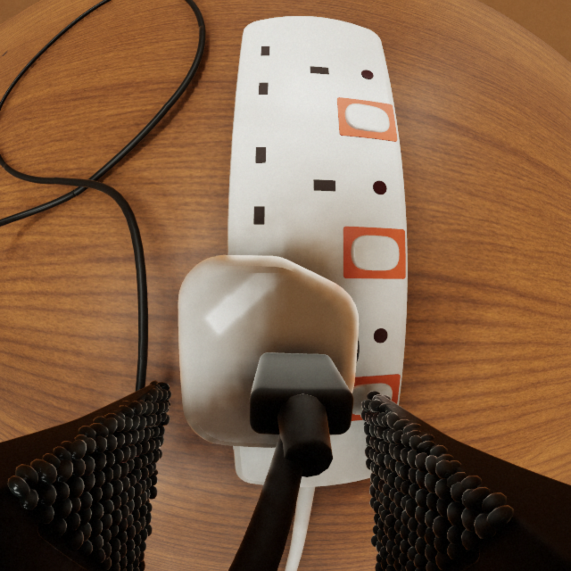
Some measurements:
depth from camera for the spot at pixel (297, 541)
I need it in metres. 0.115 metres
Is the spot at pixel (362, 284) farther from the camera than the black charging cable plug seen at (316, 413), or is it the other way around? the spot at pixel (362, 284)
What is the depth value of the spot at pixel (323, 210), in metres? 0.094 metres
